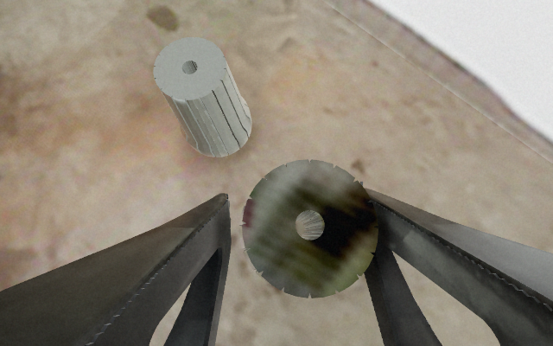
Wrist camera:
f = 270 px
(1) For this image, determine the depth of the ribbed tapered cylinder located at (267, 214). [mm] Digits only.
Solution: 65
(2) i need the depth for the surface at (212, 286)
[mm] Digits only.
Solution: 72
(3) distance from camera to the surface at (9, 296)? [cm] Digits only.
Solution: 3.0
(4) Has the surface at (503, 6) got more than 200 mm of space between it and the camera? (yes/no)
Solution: No.
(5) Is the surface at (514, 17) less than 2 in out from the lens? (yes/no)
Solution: No.
